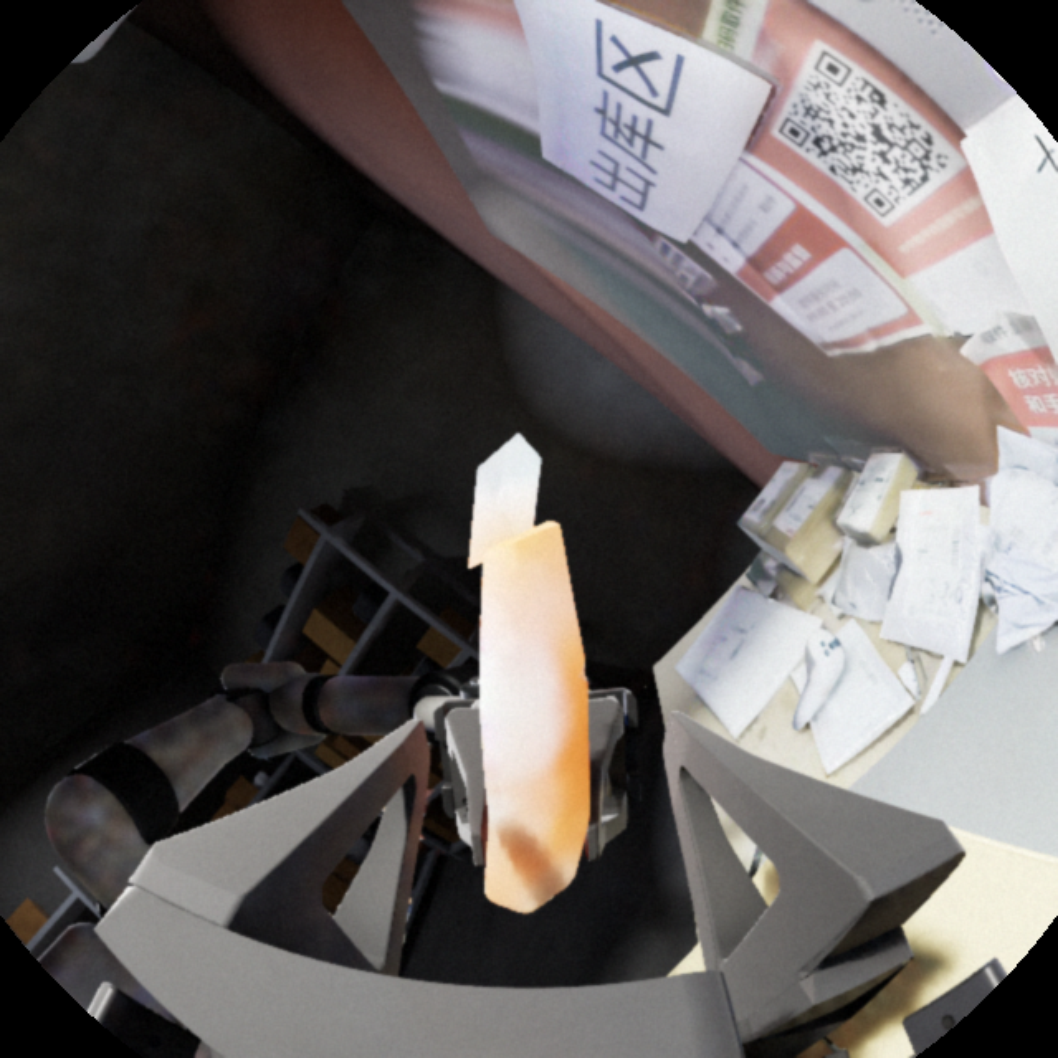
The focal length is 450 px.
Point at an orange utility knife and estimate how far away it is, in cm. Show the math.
Location: (523, 624)
Edge pixels: (479, 675), (583, 669)
Size in the image = √((583 − 479)² + (675 − 669)²) = 104 px
True size ≈ 3.0 cm
Distance from the camera = focal length × true size ÷ size in the image = 450 × 3.0 ÷ 104 = 13.0 cm
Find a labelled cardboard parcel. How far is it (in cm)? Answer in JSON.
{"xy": [756, 528], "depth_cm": 67.4}
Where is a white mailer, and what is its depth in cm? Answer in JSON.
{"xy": [835, 729], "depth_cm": 39.4}
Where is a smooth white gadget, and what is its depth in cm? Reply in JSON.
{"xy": [825, 675], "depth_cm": 44.1}
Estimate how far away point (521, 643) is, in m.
0.122
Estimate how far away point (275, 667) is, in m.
0.423
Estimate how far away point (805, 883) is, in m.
0.038
